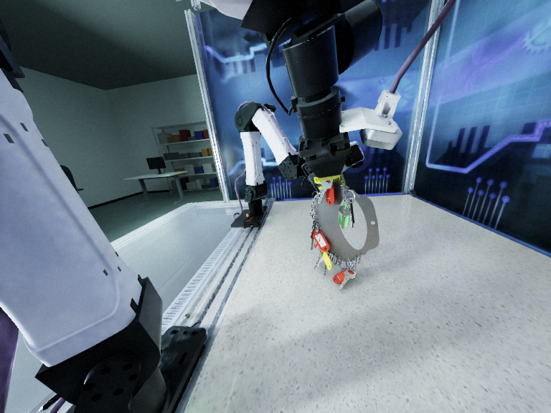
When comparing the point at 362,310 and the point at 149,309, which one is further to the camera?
the point at 362,310

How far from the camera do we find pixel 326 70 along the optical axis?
187mm

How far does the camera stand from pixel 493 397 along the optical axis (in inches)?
7.74

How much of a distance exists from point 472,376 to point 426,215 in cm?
56.4

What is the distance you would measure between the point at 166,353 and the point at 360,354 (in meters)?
0.283

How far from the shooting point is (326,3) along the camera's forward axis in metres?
0.174

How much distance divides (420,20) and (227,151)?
1045 millimetres

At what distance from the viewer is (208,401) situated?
0.217m

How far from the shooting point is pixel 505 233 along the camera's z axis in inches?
20.18

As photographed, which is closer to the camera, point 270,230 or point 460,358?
point 460,358

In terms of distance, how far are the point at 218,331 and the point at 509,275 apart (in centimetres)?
58.6

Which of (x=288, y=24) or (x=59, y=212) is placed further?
(x=288, y=24)

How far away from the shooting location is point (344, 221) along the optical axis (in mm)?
347

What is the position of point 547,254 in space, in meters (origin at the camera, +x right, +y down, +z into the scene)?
(0.673, 0.118, 0.427)

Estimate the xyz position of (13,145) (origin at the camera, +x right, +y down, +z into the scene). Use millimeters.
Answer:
(-153, -36, 101)

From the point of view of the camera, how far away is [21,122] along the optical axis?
0.364ft

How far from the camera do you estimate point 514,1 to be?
0.472 meters
